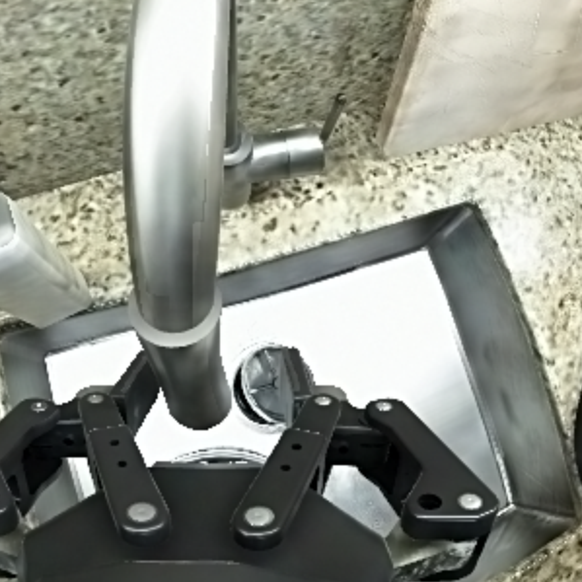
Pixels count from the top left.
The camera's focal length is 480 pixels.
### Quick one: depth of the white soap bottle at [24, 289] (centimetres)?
30.5 centimetres

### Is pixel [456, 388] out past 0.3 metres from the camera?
Yes

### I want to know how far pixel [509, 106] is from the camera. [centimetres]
46.1 centimetres

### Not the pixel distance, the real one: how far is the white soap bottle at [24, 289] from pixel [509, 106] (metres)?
0.498 metres

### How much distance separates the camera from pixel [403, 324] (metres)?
0.610 metres

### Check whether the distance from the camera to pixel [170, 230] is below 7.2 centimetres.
No

